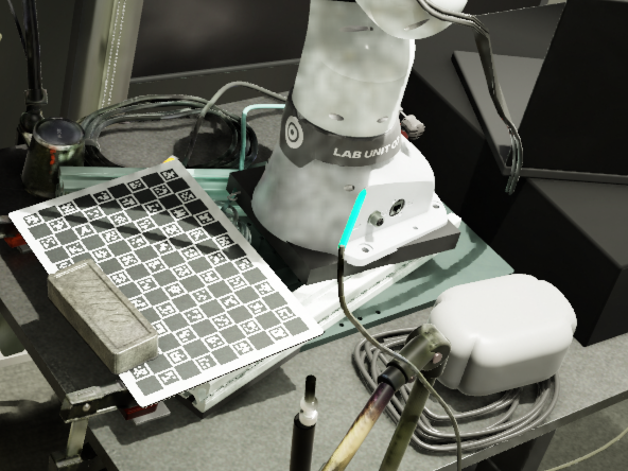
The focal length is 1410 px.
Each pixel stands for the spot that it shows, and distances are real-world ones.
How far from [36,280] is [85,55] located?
945 mm

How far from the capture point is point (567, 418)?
4.853 ft

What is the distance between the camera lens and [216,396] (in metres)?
1.35

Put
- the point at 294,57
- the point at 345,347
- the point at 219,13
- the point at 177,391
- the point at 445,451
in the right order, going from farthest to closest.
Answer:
the point at 294,57 > the point at 219,13 > the point at 345,347 > the point at 445,451 > the point at 177,391

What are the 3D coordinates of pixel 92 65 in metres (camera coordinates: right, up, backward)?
(-0.363, 0.280, -2.312)

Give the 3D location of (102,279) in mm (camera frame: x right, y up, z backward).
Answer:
(-204, -43, -1360)

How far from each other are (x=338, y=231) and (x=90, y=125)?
1.208 ft

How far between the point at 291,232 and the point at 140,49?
1008mm

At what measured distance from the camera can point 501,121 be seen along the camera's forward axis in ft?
5.37

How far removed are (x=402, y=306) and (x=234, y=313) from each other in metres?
0.23

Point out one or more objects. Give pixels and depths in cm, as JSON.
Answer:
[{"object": "white case", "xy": [520, 344], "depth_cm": 141.2}, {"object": "metal cup", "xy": [49, 144], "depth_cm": 152.4}, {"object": "cable coil", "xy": [91, 135], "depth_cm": 165.6}, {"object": "checkered calibration board", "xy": [212, 314], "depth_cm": 137.7}, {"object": "rectangular block", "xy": [100, 326], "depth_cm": 131.5}]

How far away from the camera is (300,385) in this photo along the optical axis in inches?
55.96

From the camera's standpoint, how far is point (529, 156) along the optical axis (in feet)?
5.13

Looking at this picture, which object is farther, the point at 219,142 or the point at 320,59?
the point at 219,142

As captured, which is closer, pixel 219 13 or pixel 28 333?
pixel 28 333

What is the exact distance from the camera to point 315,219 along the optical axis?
146.3 centimetres

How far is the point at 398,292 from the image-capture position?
1553mm

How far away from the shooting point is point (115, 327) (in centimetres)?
131.6
